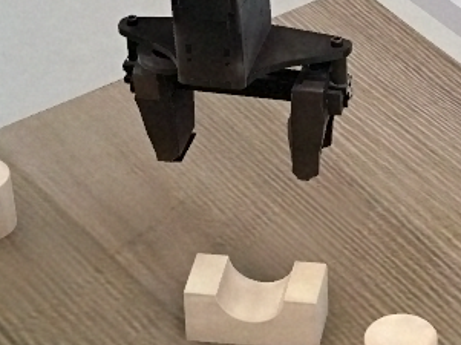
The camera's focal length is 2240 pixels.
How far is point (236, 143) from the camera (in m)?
1.156
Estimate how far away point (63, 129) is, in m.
1.166
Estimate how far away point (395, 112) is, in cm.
117.8
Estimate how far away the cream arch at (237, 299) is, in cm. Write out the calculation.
Real size ≈ 6.7 cm
Edge pixels: (184, 295), (327, 307)
Size in the image = √((327 - 184)² + (307 - 295)²) = 144 px
Distance from the camera = focal length · real size / size in the image = 2240 · 6.7 / 144 = 104.2 cm
